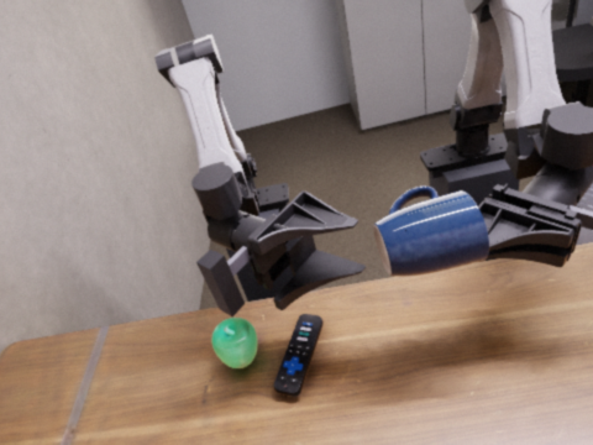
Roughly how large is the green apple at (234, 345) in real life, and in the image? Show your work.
Actual size ~ 7.5 cm
Endpoints: (234, 317), (234, 368)
Size in the image = 368 - 317 = 51 px
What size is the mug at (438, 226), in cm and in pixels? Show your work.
Actual size ~ 12.1 cm
Endpoints: (375, 242), (481, 216)
Size in the image = sqrt((481 - 375)**2 + (242 - 216)**2) = 109 px
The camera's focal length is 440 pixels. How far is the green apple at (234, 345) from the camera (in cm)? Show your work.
Depth = focal length * actual size / size in the image = 440 * 7.5 / 51 = 64.7 cm
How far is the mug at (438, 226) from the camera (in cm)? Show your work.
Depth = focal length * actual size / size in the image = 440 * 12.1 / 109 = 48.8 cm
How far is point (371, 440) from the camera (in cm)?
56.5
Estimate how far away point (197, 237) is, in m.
2.22
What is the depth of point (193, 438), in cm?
63.5
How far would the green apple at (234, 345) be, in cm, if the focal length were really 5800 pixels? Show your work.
Depth = focal length * actual size / size in the image = 5800 * 7.5 / 51 = 852.9 cm
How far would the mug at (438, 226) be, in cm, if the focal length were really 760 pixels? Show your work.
Depth = focal length * actual size / size in the image = 760 * 12.1 / 109 = 84.4 cm
